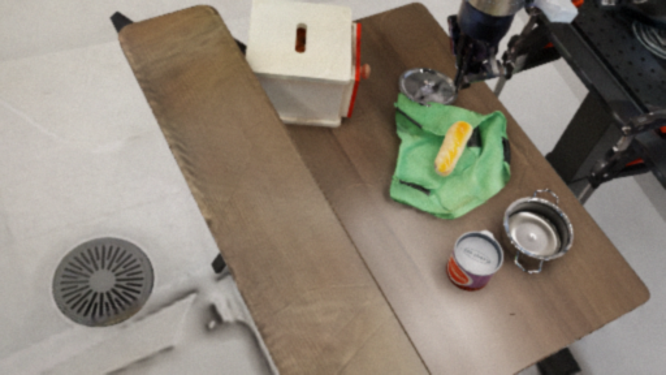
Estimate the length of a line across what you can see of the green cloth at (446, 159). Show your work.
Real span ≈ 17.1 cm
Edge pixels: (399, 151), (509, 171)
Span in pixels = √((509 - 399)² + (171 - 151)²) = 112 px
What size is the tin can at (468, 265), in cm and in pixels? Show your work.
Real span ≈ 8.4 cm
Edge pixels: (453, 284), (492, 235)
Span in pixels = √((492 - 453)² + (284 - 235)²) = 63 px
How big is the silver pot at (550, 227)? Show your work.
Real span ≈ 9.9 cm
Edge pixels: (520, 199), (551, 260)
Span in pixels = √((551 - 520)² + (260 - 199)²) = 68 px
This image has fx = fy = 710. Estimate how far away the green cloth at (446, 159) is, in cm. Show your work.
Distance from the camera = focal length · real span / span in pixels = 710 · 17.1 / 112 = 108.4 cm
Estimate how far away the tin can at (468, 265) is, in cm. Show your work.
Distance from the camera = focal length · real span / span in pixels = 710 · 8.4 / 63 = 94.7 cm
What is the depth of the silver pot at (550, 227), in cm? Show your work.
Distance from the camera = focal length · real span / span in pixels = 710 · 9.9 / 68 = 103.4 cm
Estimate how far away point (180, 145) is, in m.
0.884
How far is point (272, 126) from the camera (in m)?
0.915
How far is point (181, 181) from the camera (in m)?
1.833
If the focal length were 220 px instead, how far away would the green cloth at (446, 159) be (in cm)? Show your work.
Distance from the camera = focal length · real span / span in pixels = 220 · 17.1 / 112 = 33.6 cm
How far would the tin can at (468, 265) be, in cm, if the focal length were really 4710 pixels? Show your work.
Distance from the camera = focal length · real span / span in pixels = 4710 · 8.4 / 63 = 628.0 cm
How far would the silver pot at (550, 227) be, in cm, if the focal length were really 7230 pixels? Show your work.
Distance from the camera = focal length · real span / span in pixels = 7230 · 9.9 / 68 = 1052.6 cm
